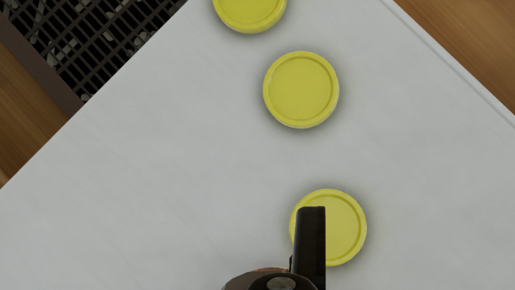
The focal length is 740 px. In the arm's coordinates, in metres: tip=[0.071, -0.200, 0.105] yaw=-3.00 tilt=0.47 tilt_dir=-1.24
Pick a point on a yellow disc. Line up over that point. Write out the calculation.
Yellow disc: pixel (313, 89)
Where the gripper would land: (419, 243)
Gap right in the image ≈ -0.044 m
Gap up in the image ≈ 0.064 m
Image right, in the arm's axes = (cos(yaw), sin(yaw)) = (cos(-3.00), sin(-3.00)) = (-0.990, -0.141)
Image up, in the arm's axes = (-sin(yaw), cos(yaw)) = (0.141, -0.990)
Move = gap right * image right + gap up * image up = -0.044 * (-0.990, -0.141) + 0.064 * (0.141, -0.990) = (0.053, -0.057) m
Goal = tip + move = (0.071, -0.200) + (0.053, -0.057) = (0.124, -0.257) m
Length of the move = sqrt(0.053^2 + (-0.057)^2) = 0.078 m
Lined up to begin with (within 0.02 m)? 0.078 >= 0.02, so no
